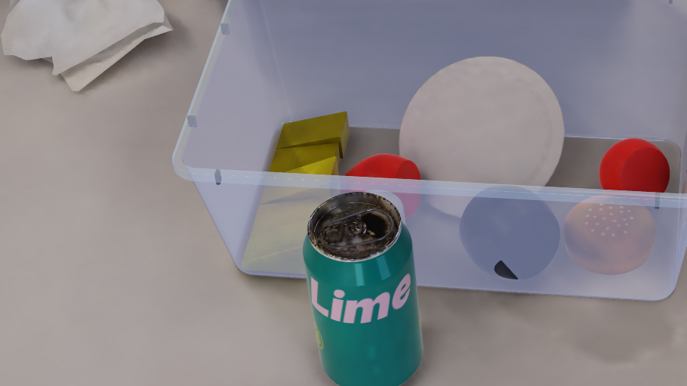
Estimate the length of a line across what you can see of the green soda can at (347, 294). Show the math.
Real size ~ 6.3 cm
Edge pixels: (310, 301), (416, 283)
Size in pixels = sqrt((416 - 310)**2 + (301 - 283)**2) = 108 px
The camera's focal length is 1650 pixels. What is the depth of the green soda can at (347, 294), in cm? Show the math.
Distance from the camera = focal length * real size / size in pixels = 1650 * 6.3 / 108 = 96.2 cm
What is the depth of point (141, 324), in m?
1.074
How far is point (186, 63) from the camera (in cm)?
126.1
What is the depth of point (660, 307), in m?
1.033
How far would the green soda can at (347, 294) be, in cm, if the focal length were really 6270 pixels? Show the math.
Distance from the camera = focal length * real size / size in pixels = 6270 * 6.3 / 108 = 365.8 cm
